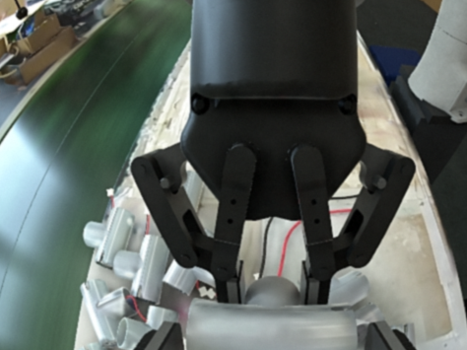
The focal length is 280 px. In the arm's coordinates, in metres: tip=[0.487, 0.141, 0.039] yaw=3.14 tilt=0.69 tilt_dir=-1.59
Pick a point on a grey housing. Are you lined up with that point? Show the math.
Grey housing: pixel (133, 264)
Spot straight below the gripper: (274, 338)
Error right in the image: about -0.147 m
Error up in the image: about 0.068 m
Image right, in the arm's axes = (cos(yaw), sin(yaw)) = (cos(3.14), sin(3.14)) = (-1.000, 0.002)
Image up, in the arm's axes = (-sin(yaw), cos(yaw)) = (-0.002, -1.000)
Move = error right * image right + error up * image up = -0.147 * (-1.000, 0.002) + 0.068 * (-0.002, -1.000) = (0.147, -0.068) m
Target = tip + move = (0.487, 0.141) + (0.147, -0.068) = (0.634, 0.073) m
Distance to move = sqrt(0.147^2 + (-0.068)^2) = 0.162 m
Lined up (within 0.02 m)? 0.162 >= 0.02, so no
